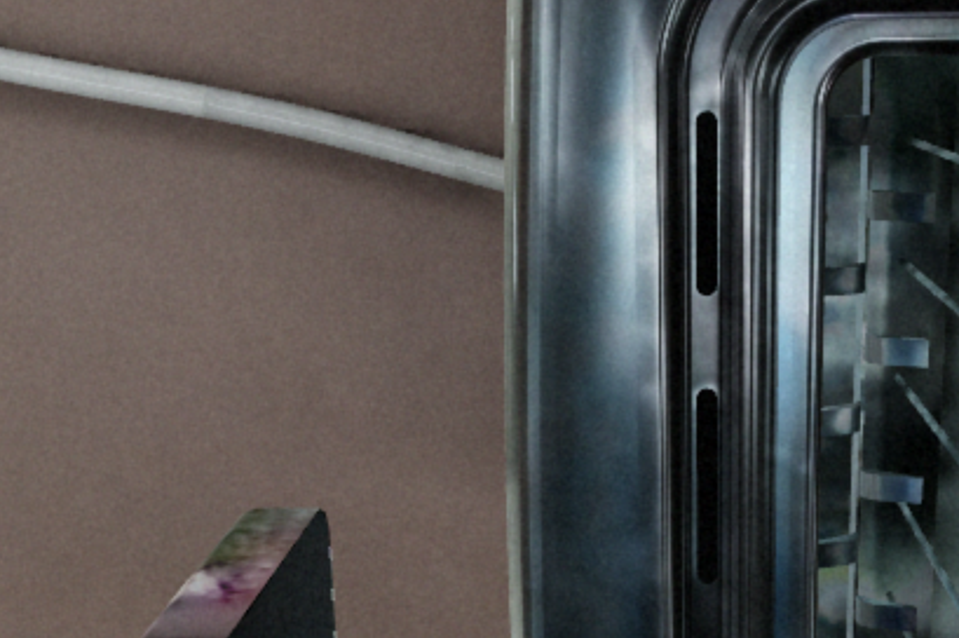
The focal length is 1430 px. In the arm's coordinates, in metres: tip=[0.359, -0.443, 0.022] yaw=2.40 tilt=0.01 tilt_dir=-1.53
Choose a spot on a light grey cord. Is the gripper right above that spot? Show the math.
Light grey cord: pixel (24, 64)
Going straight down, the gripper lands at: (644, 473)
Error right in the image ≈ -0.138 m
Error up in the image ≈ 0.039 m
Image right, in the arm's axes = (cos(yaw), sin(yaw)) = (cos(2.40), sin(2.40)) = (-0.737, 0.675)
Image up, in the arm's axes = (-sin(yaw), cos(yaw)) = (-0.675, -0.737)
Move = error right · image right + error up · image up = -0.138 · (-0.737, 0.675) + 0.039 · (-0.675, -0.737) = (0.075, -0.122) m
Target = tip + move = (0.359, -0.443) + (0.075, -0.122) = (0.434, -0.565) m
Distance to move = √(0.075² + (-0.122)²) = 0.143 m
Lined up (within 0.02 m)? 0.143 ≥ 0.02, so no
